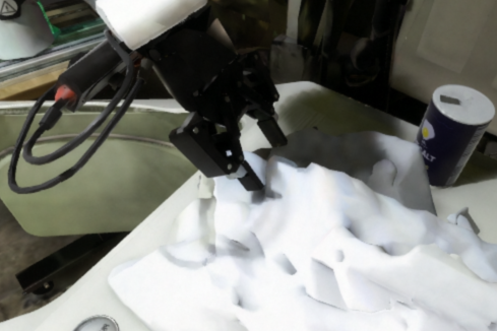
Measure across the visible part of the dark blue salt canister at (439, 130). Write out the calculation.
True size ≈ 8.4 cm
Endpoints: (421, 120), (473, 150)
Size in the image = sqrt((473 - 421)^2 + (150 - 120)^2) = 60 px
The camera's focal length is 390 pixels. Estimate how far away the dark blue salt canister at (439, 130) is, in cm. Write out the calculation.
Depth = focal length * true size / size in the image = 390 * 8.4 / 60 = 54.6 cm
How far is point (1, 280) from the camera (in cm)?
135.6
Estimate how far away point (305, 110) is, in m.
0.704
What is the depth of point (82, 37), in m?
1.002
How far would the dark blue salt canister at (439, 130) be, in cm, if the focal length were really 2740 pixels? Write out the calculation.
Depth = focal length * true size / size in the image = 2740 * 8.4 / 60 = 383.6 cm
